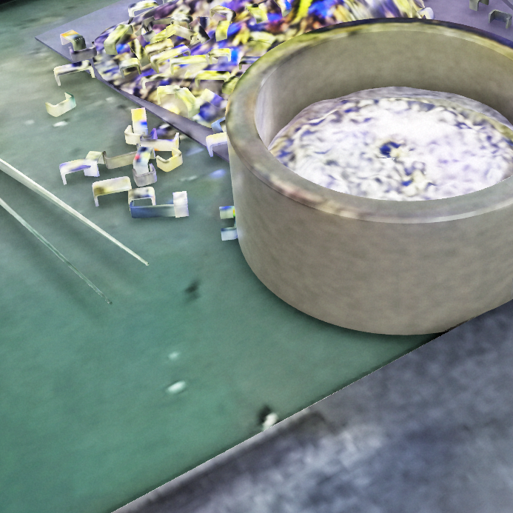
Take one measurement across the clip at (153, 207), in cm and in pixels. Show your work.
Physical size ≈ 1.8 cm
Edge pixels: (130, 210), (187, 203)
Apparent size = √((187 - 130)² + (210 - 203)²) = 57 px
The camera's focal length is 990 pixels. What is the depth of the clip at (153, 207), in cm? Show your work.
Depth = focal length × physical size / apparent size = 990 × 1.8 / 57 = 31.3 cm
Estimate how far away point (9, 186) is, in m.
0.325
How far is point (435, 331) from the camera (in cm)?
27.0
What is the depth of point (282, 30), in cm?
37.0
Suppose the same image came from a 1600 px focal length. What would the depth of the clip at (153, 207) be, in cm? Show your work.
Depth = focal length × physical size / apparent size = 1600 × 1.8 / 57 = 50.5 cm
